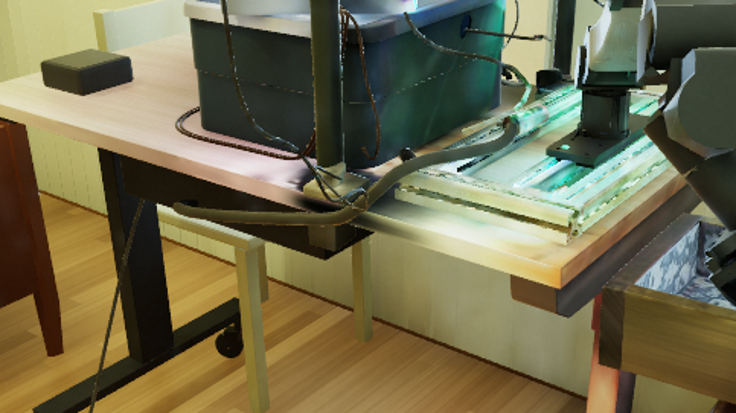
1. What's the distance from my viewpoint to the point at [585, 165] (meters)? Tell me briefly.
Close to 1.22 meters.
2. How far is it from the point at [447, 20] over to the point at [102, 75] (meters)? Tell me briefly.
Estimated: 0.67 meters.
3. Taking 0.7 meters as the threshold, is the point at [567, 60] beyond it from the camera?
yes
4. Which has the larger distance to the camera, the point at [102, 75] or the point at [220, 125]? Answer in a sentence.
That would be the point at [102, 75].
